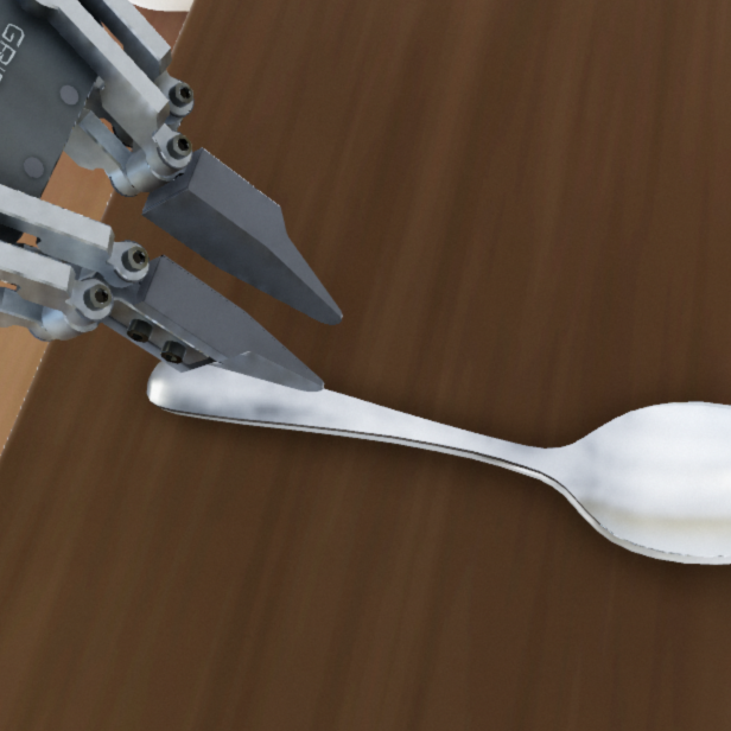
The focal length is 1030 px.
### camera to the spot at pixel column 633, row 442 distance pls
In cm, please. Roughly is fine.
30 centimetres

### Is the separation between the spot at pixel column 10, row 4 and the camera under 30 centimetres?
yes

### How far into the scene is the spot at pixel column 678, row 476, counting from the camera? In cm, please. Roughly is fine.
29 centimetres

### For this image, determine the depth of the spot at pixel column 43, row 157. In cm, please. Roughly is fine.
21 centimetres

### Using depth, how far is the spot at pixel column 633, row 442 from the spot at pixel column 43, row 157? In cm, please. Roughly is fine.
18 centimetres

